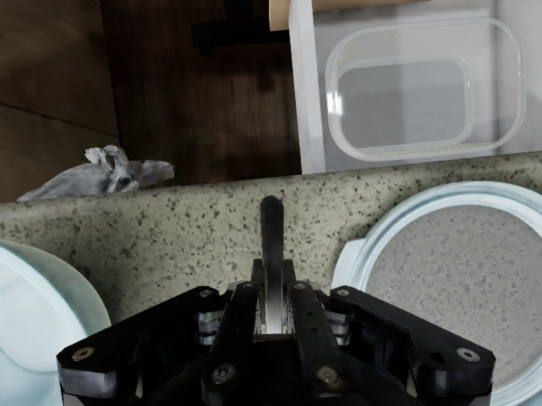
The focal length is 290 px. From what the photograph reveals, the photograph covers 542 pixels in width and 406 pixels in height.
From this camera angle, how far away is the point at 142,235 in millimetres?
220

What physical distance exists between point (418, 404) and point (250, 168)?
102.0cm

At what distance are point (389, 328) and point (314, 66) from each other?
9.11 inches

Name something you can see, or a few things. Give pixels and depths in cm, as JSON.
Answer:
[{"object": "clear plastic container", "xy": [384, 81], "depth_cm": 33.3}]

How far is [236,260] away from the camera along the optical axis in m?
0.221

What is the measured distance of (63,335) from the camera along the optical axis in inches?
8.76

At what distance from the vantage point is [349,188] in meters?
0.217

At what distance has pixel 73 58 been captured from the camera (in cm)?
75.9

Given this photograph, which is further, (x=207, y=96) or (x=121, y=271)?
(x=207, y=96)

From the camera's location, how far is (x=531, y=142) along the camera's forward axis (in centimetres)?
30.3

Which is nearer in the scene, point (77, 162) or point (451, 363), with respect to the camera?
point (451, 363)

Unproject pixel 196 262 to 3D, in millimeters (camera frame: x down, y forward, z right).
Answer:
(46, 221, -57)

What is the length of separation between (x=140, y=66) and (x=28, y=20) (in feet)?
1.433

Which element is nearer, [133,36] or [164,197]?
[164,197]

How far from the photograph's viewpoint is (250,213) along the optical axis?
219 millimetres

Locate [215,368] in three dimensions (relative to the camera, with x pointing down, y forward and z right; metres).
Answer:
(0.042, 0.072, -0.014)

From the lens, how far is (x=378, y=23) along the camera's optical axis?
0.331 meters

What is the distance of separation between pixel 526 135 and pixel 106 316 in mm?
425
